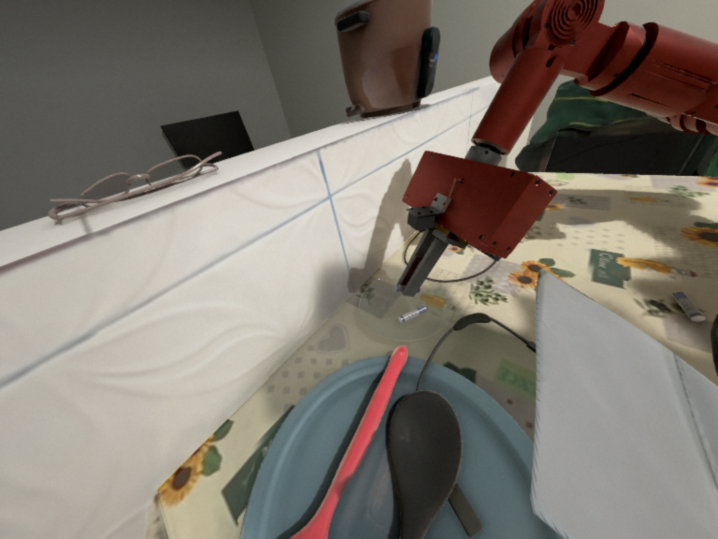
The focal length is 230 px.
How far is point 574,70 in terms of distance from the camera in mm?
242

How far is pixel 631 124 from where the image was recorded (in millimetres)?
747

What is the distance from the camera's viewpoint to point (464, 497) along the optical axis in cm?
18.5

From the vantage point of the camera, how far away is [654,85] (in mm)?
231

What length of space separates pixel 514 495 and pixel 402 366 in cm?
13.4

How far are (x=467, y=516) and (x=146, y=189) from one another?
392 millimetres

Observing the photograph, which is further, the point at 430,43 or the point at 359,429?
the point at 430,43

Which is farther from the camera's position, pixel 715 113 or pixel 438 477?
pixel 715 113

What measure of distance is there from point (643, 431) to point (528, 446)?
103mm

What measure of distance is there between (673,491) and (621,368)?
0.058m

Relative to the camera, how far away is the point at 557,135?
861 millimetres

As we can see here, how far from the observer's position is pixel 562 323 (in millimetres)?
152

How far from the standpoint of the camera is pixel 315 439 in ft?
0.795

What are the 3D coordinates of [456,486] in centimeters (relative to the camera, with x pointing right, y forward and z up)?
(8.3, 19.1, -18.3)

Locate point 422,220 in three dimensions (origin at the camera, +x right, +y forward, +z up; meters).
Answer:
(0.072, 0.258, 0.056)

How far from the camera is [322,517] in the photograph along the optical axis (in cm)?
18.3
